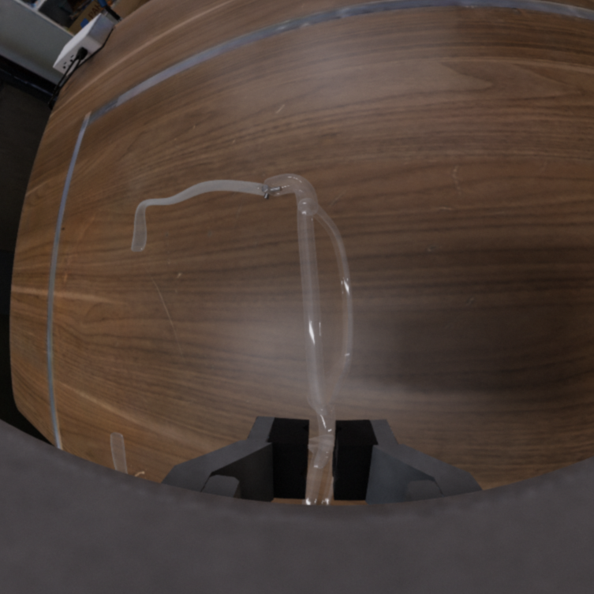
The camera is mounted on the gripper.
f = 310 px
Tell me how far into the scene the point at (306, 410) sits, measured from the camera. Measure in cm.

18.0 cm

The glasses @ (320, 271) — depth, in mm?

78 mm

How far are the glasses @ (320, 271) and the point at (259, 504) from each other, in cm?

5.6 cm

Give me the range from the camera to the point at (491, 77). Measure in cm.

14.1 cm

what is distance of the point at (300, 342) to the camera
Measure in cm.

18.4 cm

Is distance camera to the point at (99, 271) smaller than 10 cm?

Nope

